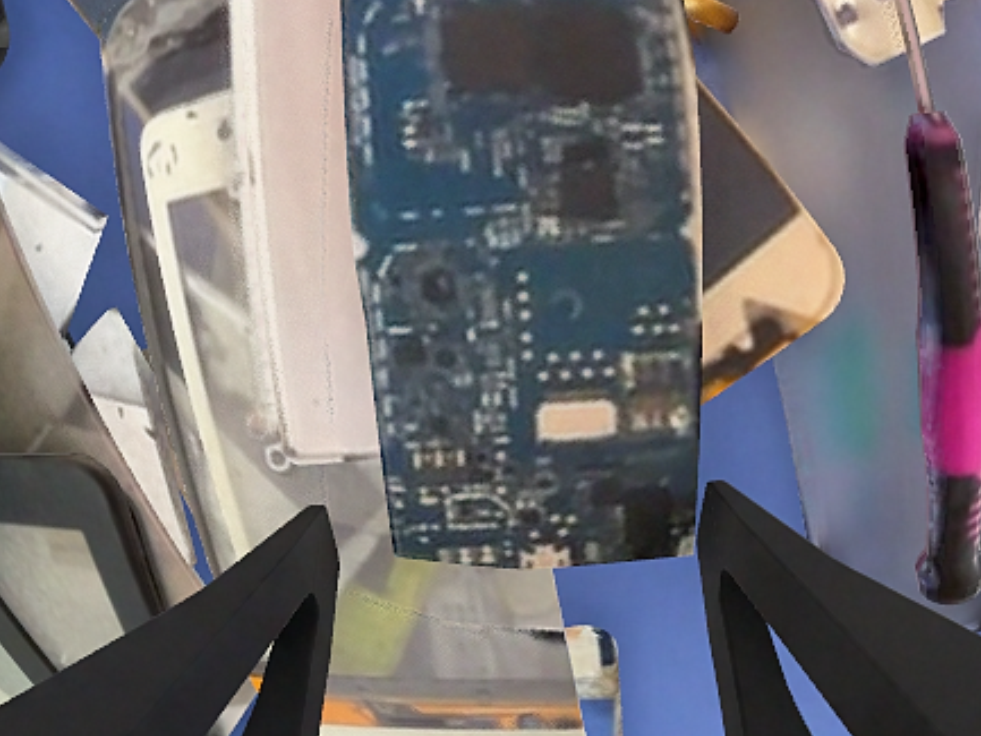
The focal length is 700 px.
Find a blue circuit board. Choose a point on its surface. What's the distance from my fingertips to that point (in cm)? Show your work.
Where the fingertips would meet: pixel (515, 525), depth ≈ 11.3 cm
Blue circuit board: pixel (501, 114), depth ≈ 9.3 cm
Forward = object depth - fingertip depth = 9.3 - 11.3 = -2.0 cm
Right of the fingertips ≈ -0.2 cm
Down from the fingertips ≈ -6.1 cm
Total distance = sqrt(forward^2 + right^2 + down^2) = sqrt((-2.0)^2 + (-0.2)^2 + (-6.1)^2) = 6.4 cm
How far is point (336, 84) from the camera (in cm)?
9.5
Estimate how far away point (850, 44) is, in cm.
10.7
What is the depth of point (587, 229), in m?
0.097
